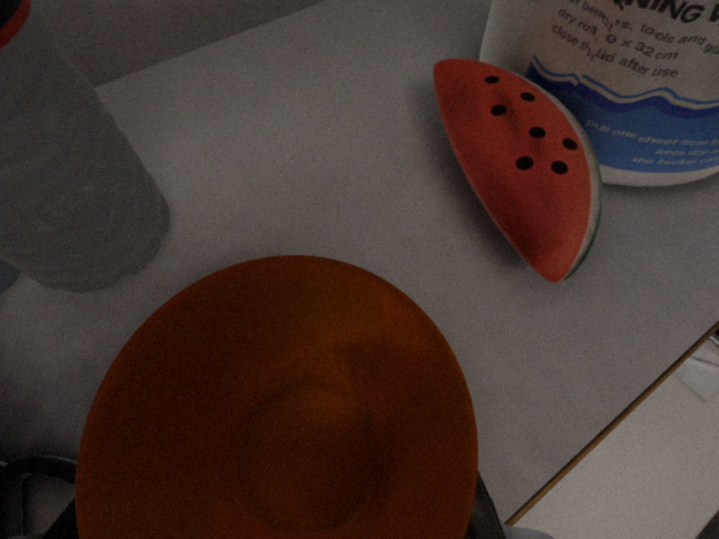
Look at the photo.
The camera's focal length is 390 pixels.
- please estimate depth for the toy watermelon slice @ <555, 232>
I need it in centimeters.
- 15.2 centimeters.
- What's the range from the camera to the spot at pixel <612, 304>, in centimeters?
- 18.5 centimeters.
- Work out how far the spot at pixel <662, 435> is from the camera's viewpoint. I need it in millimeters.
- 652 millimeters.
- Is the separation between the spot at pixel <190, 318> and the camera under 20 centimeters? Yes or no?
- Yes.
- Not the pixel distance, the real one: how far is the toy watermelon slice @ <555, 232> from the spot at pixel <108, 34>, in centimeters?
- 26.6 centimeters.
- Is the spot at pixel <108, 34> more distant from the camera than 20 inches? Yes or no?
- No.
